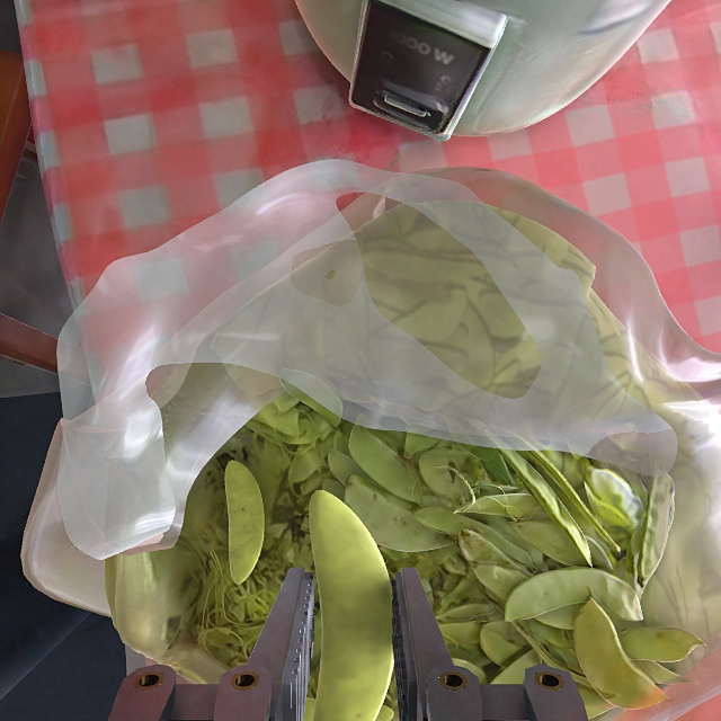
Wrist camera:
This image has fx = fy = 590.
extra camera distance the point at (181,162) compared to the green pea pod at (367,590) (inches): 11.4
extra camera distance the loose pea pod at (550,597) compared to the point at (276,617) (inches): 7.8
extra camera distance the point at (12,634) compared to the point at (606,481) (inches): 8.6
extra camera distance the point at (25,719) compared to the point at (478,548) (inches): 19.9
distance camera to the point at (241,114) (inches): 18.8
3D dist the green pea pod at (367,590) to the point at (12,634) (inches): 22.2
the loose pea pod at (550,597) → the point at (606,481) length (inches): 3.1
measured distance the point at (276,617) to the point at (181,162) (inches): 15.9
